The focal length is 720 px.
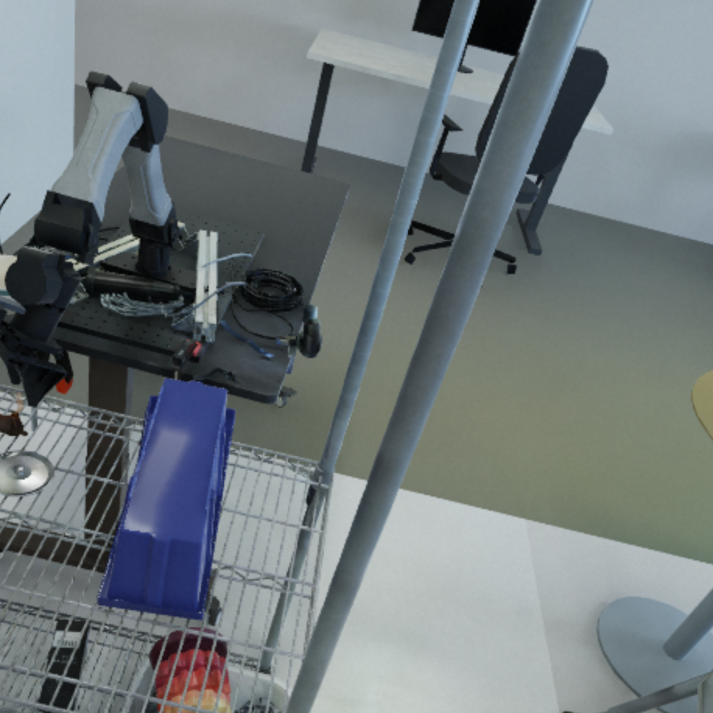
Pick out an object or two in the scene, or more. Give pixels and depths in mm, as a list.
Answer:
- silver lid (7,470): 999 mm

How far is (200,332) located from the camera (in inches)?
52.31

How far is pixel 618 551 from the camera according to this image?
2326 millimetres

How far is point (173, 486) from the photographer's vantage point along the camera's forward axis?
895 mm

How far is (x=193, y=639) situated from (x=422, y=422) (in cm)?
92.5

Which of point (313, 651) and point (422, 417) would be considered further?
point (313, 651)

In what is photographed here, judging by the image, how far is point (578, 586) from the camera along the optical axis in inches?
84.44

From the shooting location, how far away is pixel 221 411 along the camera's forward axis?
3.442 ft

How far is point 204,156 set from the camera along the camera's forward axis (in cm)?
219.7

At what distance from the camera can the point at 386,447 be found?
0.522 m

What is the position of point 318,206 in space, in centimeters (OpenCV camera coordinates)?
(-11.4, -41.3, 207.7)

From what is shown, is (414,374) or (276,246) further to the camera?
(276,246)

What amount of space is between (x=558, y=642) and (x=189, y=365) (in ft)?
4.311

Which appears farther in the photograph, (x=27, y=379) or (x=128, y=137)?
(x=128, y=137)

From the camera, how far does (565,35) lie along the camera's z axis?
0.383 metres

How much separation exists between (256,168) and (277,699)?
150.9 centimetres

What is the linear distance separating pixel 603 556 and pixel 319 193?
141.3cm

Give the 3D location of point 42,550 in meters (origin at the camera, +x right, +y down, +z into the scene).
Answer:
(-0.755, 0.463, 1.633)
